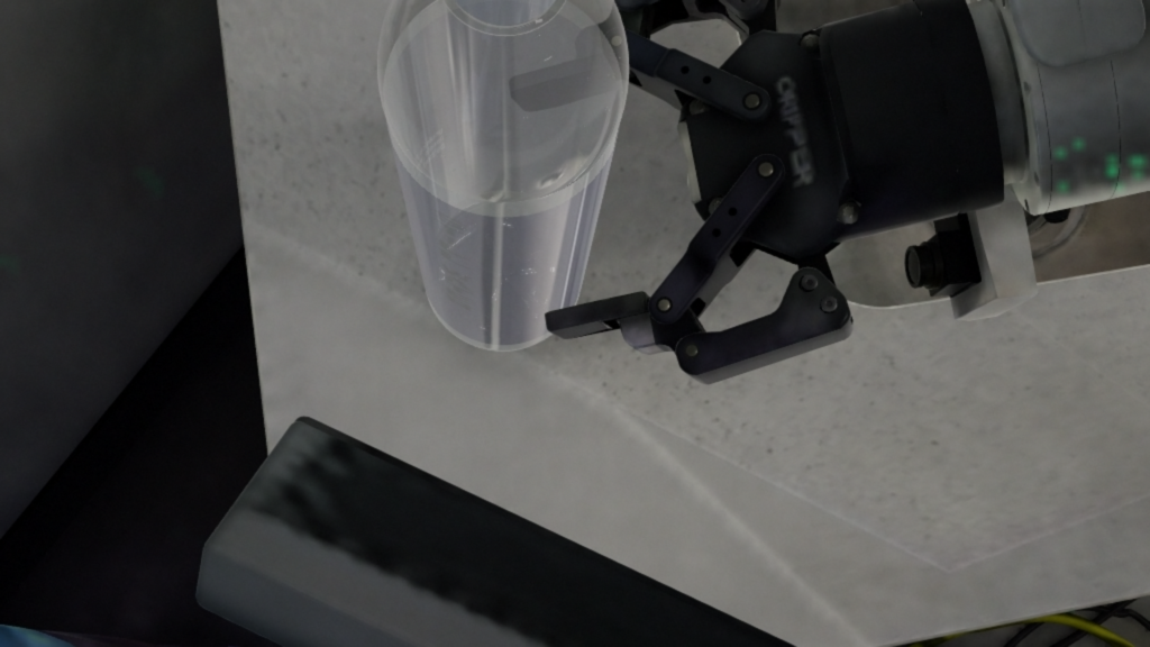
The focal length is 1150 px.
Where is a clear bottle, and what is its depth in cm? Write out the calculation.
Pixel: (508, 192)
Opposite edges: (398, 175), (607, 175)
Apparent span = 607 - 398 = 209 px
Real span ≈ 6.5 cm
Distance from the camera = focal length · real span / apparent span = 1150 · 6.5 / 209 = 35.8 cm
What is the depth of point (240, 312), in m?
1.408
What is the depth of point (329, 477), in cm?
28.5
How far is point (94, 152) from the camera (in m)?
0.927
